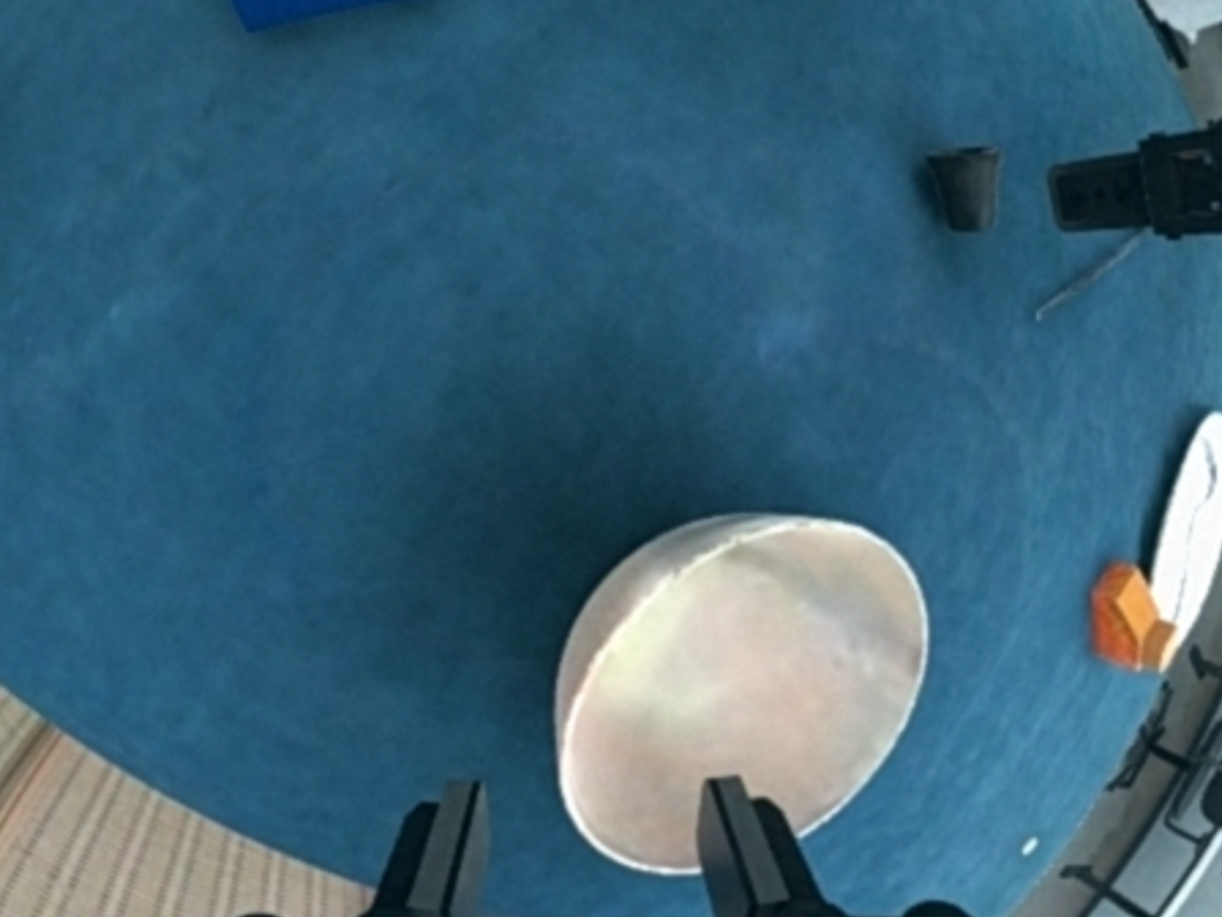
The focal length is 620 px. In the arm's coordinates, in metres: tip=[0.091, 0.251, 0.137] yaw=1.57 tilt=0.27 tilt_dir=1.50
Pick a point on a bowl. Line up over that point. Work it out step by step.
Bowl: pixel (800, 708)
Going straight down, the gripper lands at: (516, 645)
Error right in the image ≈ 0.097 m
Error up in the image ≈ -0.034 m
Image right, in the arm's axes = (cos(yaw), sin(yaw)) = (cos(1.57), sin(1.57)) = (0.001, 1.000)
Image up, in the arm's axes = (-sin(yaw), cos(yaw)) = (-1.000, 0.001)
Move = error right · image right + error up · image up = 0.097 · (0.001, 1.000) + (-0.034) · (-1.000, 0.001) = (0.034, 0.097) m
Target = tip + move = (0.091, 0.251) + (0.034, 0.097) = (0.125, 0.348) m
Distance to move = √(0.034² + 0.097²) = 0.103 m
Lined up already (within 0.02 m)? 0.103 ≥ 0.02, so no
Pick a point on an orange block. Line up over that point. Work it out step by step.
Orange block: pixel (1119, 588)
Going straight down, the gripper lands at: (516, 645)
Error right in the image ≈ 0.359 m
Error up in the image ≈ -0.049 m (measured in the arm's xy plane; from this camera angle, the point appears above the landing spot)
Image right, in the arm's axes = (cos(yaw), sin(yaw)) = (cos(1.57), sin(1.57)) = (0.001, 1.000)
Image up, in the arm's axes = (-sin(yaw), cos(yaw)) = (-1.000, 0.001)
Move = error right · image right + error up · image up = 0.359 · (0.001, 1.000) + (-0.049) · (-1.000, 0.001) = (0.049, 0.359) m
Target = tip + move = (0.091, 0.251) + (0.049, 0.359) = (0.140, 0.610) m
Distance to move = √(0.049² + 0.359²) = 0.362 m
Lined up already (within 0.02 m)? 0.362 ≥ 0.02, so no
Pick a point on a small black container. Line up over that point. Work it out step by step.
Small black container: pixel (958, 189)
Going straight down, the gripper lands at: (516, 645)
Error right in the image ≈ 0.164 m
Error up in the image ≈ 0.153 m
Image right, in the arm's axes = (cos(yaw), sin(yaw)) = (cos(1.57), sin(1.57)) = (0.001, 1.000)
Image up, in the arm's axes = (-sin(yaw), cos(yaw)) = (-1.000, 0.001)
Move = error right · image right + error up · image up = 0.164 · (0.001, 1.000) + 0.153 · (-1.000, 0.001) = (-0.153, 0.164) m
Target = tip + move = (0.091, 0.251) + (-0.153, 0.164) = (-0.062, 0.415) m
Distance to move = √((-0.153)² + 0.164²) = 0.224 m
Lined up already (within 0.02 m)? 0.224 ≥ 0.02, so no
